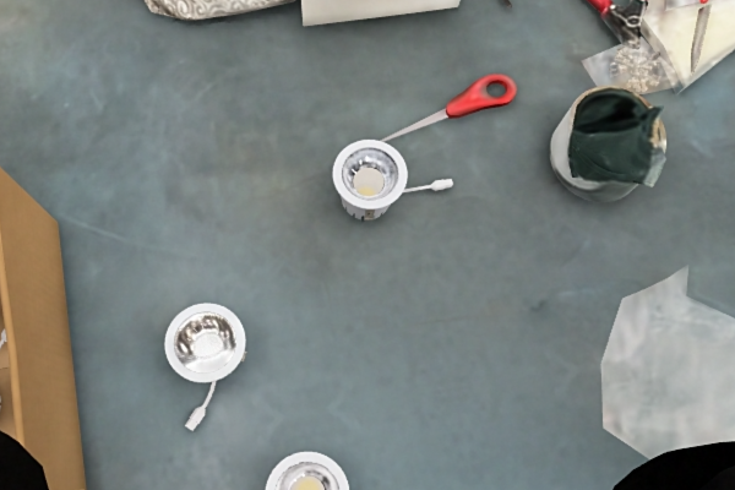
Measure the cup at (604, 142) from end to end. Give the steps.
True size: about 9.8 cm
Endpoints: (560, 122), (661, 169)
Apparent size = sqrt((661 - 560)^2 + (169 - 122)^2) = 111 px
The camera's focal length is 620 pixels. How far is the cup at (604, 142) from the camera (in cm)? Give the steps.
Depth = focal length * true size / apparent size = 620 * 9.8 / 111 = 54.7 cm
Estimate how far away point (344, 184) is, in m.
0.549
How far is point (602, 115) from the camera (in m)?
0.560
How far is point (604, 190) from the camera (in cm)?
57.6
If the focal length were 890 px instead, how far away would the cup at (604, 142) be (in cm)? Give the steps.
Depth = focal length * true size / apparent size = 890 * 9.8 / 111 = 78.6 cm
